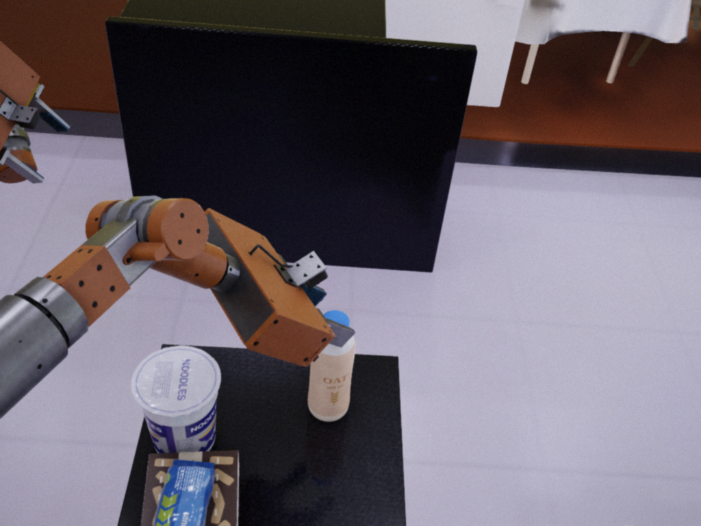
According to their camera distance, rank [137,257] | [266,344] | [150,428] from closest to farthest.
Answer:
[137,257] → [266,344] → [150,428]

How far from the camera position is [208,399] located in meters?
0.823

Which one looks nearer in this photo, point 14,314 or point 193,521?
point 14,314

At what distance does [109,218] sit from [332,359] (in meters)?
0.354

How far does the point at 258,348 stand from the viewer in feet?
2.213

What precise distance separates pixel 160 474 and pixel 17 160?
0.543m

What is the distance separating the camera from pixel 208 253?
66.5 cm

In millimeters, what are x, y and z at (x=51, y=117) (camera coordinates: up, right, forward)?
(223, -458, 1167)

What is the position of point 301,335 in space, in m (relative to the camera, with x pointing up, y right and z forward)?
(-0.067, -0.045, 0.696)

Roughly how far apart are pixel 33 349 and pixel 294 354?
0.273 m

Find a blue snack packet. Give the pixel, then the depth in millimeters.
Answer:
[189, 501], 781 millimeters

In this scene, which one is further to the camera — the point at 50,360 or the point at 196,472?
the point at 196,472

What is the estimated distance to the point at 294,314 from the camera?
687mm

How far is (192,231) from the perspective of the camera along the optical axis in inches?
22.21

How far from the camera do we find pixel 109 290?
54.2cm

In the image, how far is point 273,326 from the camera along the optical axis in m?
0.665

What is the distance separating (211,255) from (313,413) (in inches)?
13.49

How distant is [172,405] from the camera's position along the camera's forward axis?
32.06 inches
